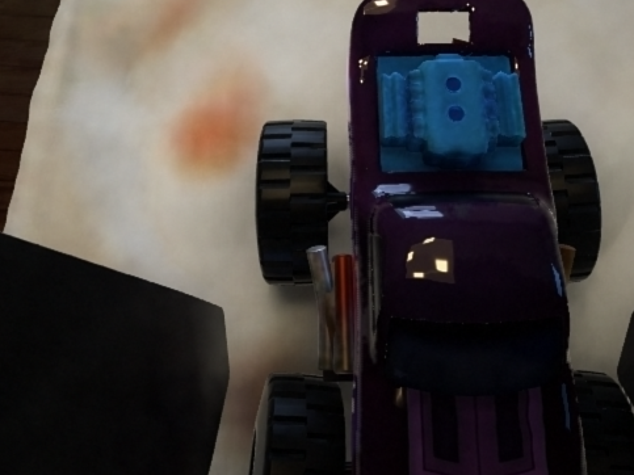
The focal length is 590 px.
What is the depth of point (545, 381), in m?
0.064
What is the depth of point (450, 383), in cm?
6.3
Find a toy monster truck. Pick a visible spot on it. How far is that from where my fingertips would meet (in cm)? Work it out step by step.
Where the fingertips would meet: pixel (425, 338), depth ≈ 7.7 cm
Toy monster truck: pixel (466, 403), depth ≈ 6.3 cm
Forward = object depth - fingertip depth = 6.3 - 7.7 = -1.4 cm
Right of the fingertips ≈ 0.2 cm
Down from the fingertips ≈ 0.3 cm
Distance = √(forward² + right² + down²) = √((-1.4)² + 0.2² + 0.3²) = 1.4 cm
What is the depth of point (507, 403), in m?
0.063
